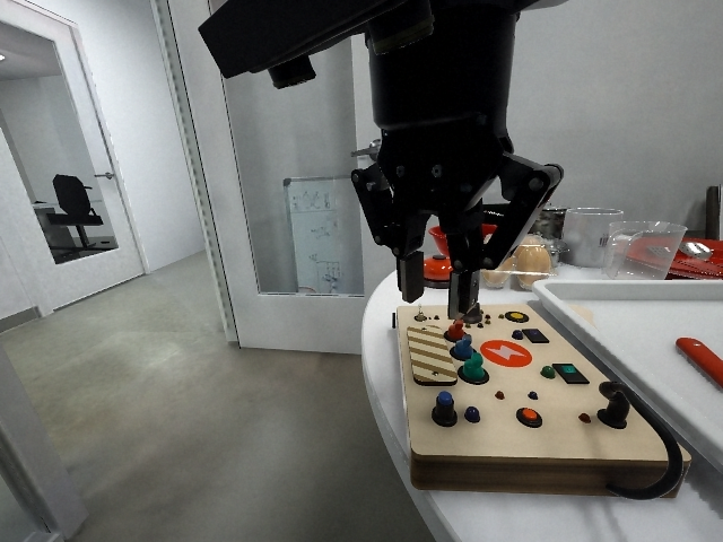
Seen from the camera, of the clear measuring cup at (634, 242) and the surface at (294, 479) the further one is the surface at (294, 479).
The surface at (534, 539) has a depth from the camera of 0.149 m.
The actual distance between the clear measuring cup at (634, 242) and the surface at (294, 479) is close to 1.057 m.
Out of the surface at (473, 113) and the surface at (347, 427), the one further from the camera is the surface at (347, 427).
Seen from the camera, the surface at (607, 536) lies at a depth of 0.148 m.
